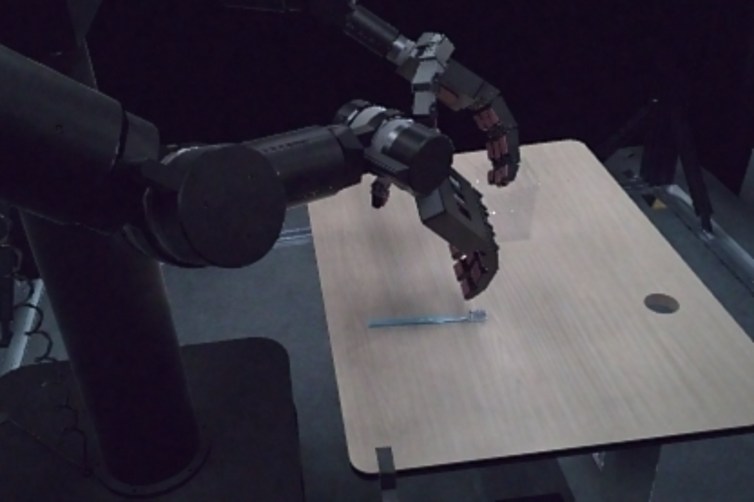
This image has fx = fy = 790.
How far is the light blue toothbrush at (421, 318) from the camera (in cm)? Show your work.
Physical span ≈ 18.1 cm
Endpoints: (368, 321), (485, 315)
Apparent span = √((485 − 368)² + (321 − 315)²) = 117 px
Distance = focal length × physical span ÷ apparent span = 790 × 18.1 ÷ 117 = 122.2 cm
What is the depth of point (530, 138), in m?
2.704
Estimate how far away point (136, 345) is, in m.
1.140
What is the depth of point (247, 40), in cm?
251.3
